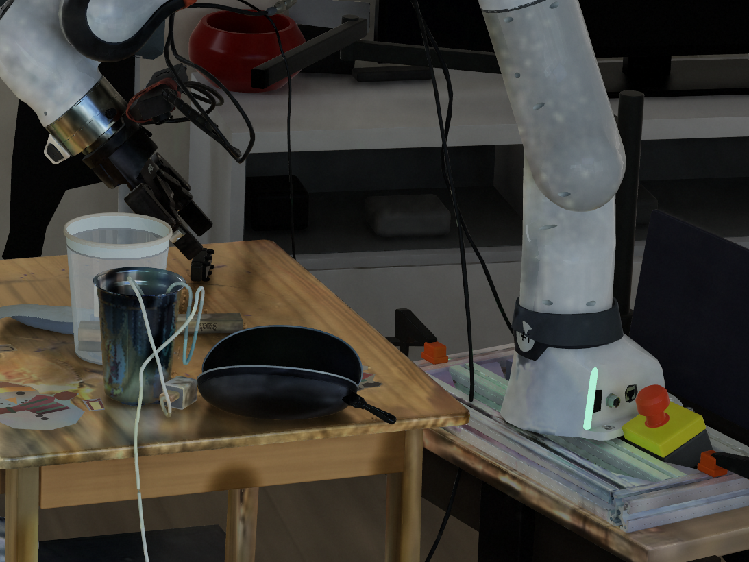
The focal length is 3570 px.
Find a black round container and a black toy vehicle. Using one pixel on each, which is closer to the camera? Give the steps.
Black round container: pixel (300, 380), depth: about 357.5 cm
Black toy vehicle: pixel (199, 272), depth: about 401.8 cm
Compare the depths: 357.5 < 401.8
Closer to the camera: black round container
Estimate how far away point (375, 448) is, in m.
3.67
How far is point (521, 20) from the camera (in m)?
4.07
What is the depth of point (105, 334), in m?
3.62
